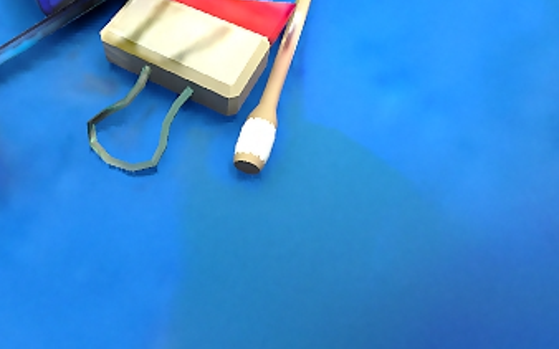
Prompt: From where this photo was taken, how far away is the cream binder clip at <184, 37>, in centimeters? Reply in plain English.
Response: About 8.8 cm.

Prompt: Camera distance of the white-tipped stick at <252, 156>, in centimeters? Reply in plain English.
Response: Around 8.6 cm.

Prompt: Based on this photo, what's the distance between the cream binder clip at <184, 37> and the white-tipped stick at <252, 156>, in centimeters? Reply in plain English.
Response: Close to 1.9 cm.

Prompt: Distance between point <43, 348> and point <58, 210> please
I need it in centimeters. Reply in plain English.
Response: About 1.9 cm apart.

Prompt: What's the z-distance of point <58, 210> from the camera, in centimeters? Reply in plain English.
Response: I'd estimate 8.4 cm.

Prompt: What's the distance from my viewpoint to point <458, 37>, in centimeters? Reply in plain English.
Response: It's roughly 10.3 cm from the lens.

